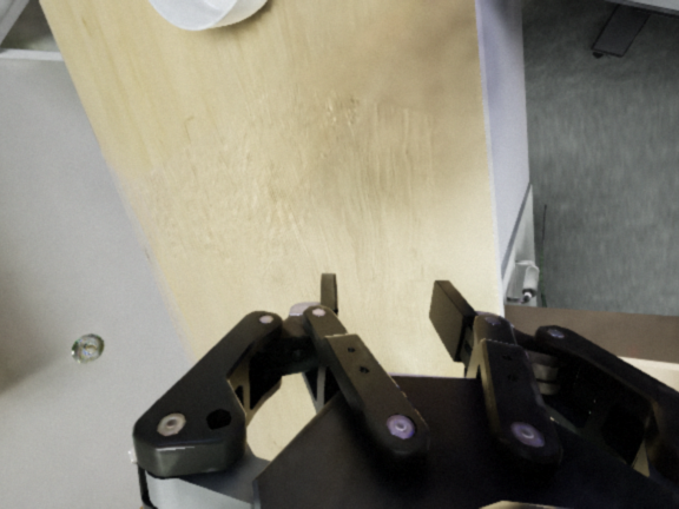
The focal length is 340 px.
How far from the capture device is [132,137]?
549 millimetres

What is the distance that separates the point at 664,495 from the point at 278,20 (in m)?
0.42

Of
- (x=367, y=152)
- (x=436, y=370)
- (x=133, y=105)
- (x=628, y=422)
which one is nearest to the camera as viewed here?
(x=628, y=422)

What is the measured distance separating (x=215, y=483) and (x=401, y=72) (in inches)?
13.20

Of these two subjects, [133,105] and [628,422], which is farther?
[133,105]

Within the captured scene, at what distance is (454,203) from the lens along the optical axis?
33.6 cm

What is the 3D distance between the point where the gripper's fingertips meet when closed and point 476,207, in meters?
0.20

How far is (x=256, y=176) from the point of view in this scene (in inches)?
17.60

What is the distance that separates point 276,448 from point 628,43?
3.918 feet

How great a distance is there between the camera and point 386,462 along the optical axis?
6.6 centimetres

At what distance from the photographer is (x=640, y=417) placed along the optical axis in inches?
3.66

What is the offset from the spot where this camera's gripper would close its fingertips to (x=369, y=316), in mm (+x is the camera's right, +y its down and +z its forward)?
(17, 61, 271)

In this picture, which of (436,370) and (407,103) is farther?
(436,370)

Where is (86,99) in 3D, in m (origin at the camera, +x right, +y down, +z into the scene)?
(-0.448, -0.274, 0.575)

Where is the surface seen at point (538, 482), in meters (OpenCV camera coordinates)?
(0.038, 0.044, 0.068)

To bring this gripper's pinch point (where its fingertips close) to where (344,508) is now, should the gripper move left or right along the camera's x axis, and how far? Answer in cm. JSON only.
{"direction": "left", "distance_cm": 2.0}

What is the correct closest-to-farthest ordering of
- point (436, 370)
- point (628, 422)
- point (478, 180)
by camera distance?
point (628, 422) < point (478, 180) < point (436, 370)

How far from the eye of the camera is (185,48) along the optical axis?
1.393 feet

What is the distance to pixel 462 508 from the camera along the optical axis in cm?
6.2

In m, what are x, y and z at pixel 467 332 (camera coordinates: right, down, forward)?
(0.048, 0.030, 0.132)

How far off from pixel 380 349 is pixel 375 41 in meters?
0.35

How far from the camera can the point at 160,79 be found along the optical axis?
46.7cm

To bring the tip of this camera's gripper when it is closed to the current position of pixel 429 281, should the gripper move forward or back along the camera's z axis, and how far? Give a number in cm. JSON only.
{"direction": "forward", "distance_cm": 20.9}

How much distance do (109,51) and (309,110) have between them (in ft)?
1.23

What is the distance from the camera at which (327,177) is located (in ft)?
1.29

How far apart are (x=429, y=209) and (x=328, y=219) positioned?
4.87 inches
